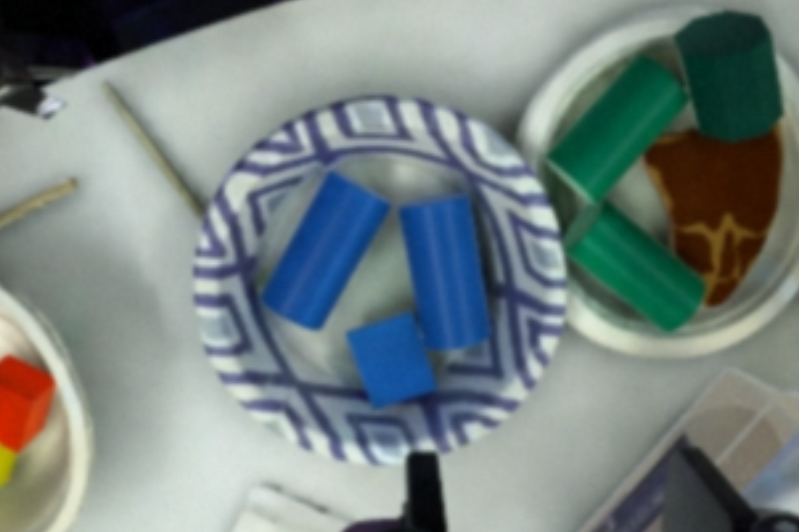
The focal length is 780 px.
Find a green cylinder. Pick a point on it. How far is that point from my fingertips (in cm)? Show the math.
Where the fingertips would meet: pixel (552, 483), depth ≈ 17.0 cm
Green cylinder: pixel (646, 101), depth ≈ 28.6 cm
Ahead = object depth − fingertip depth = 28.6 − 17.0 = 11.6 cm
Right of the fingertips ≈ 6.4 cm
Down from the fingertips ≈ -12.8 cm
Total distance = √(ahead² + right² + down²) = √(11.6² + 6.4² + (-12.8)²) = 18.4 cm
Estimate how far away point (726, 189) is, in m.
0.313
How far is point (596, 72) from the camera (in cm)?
30.0
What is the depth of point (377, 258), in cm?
33.7
